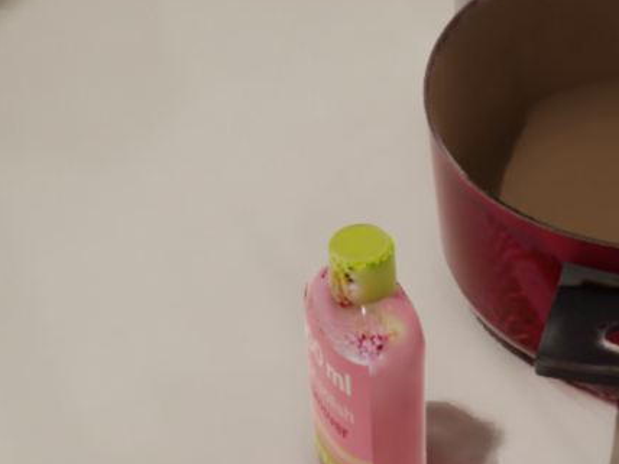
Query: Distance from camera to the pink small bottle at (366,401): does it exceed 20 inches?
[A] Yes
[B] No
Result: [A] Yes
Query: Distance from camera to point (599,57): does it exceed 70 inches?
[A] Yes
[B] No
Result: [B] No
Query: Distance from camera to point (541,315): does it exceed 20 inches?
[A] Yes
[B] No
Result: [A] Yes
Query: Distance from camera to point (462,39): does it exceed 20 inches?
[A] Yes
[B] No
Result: [A] Yes
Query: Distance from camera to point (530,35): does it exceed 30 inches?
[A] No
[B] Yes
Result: [B] Yes
